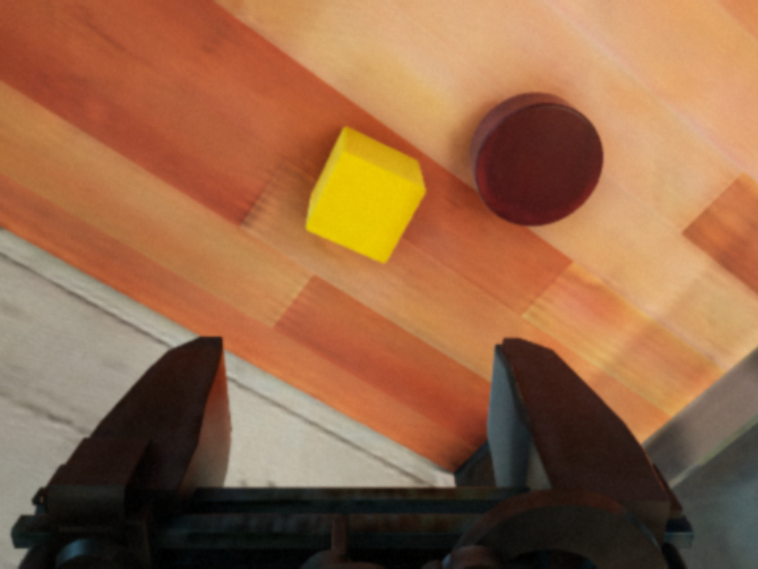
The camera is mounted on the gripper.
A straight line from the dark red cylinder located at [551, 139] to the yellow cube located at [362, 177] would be 6 cm long.
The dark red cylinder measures 4 cm across.
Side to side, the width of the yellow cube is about 3 cm.
